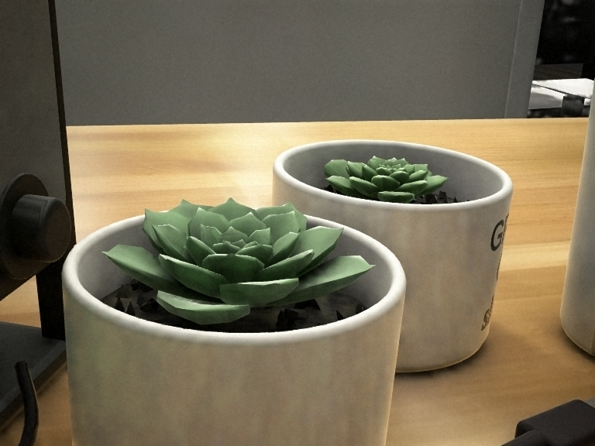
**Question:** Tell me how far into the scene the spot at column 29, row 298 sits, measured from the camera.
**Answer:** 300 millimeters

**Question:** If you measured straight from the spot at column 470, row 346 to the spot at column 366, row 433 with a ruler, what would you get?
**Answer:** 95 millimeters

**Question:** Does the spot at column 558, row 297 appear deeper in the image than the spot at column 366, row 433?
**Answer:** Yes

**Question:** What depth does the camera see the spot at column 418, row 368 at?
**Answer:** 262 millimeters

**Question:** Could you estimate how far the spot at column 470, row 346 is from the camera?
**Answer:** 270 millimeters

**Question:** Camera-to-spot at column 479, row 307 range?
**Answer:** 266 millimeters

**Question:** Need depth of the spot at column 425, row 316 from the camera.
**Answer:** 255 millimeters

